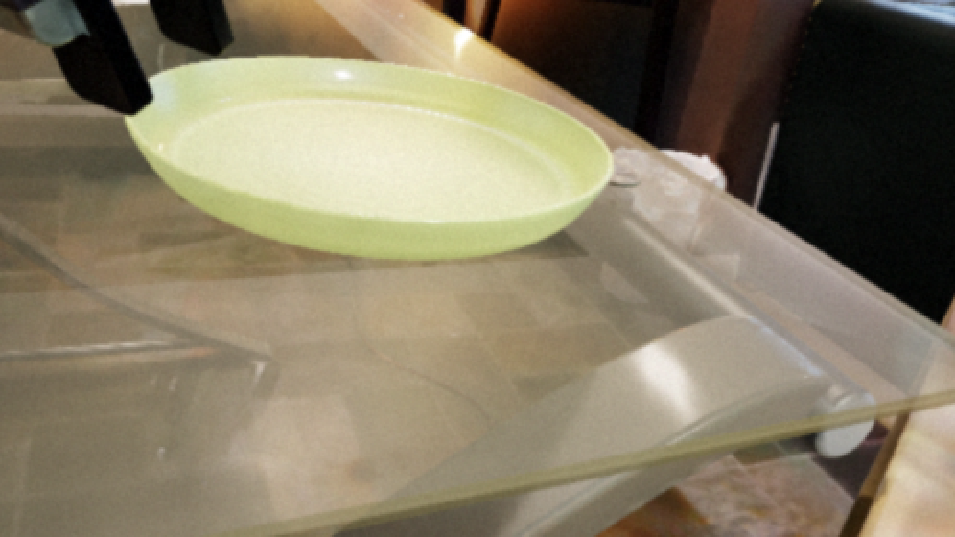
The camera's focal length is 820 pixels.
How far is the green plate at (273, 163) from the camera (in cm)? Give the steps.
True span ~ 17.8 cm
Edge pixels: (128, 129), (602, 188)
Span in pixels = sqrt((602 - 128)**2 + (188 - 129)**2) = 478 px
Depth = focal length * true span / span in pixels = 820 * 17.8 / 478 = 30.5 cm
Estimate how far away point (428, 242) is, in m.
0.25
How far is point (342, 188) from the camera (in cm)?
30.1
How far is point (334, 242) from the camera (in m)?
0.25
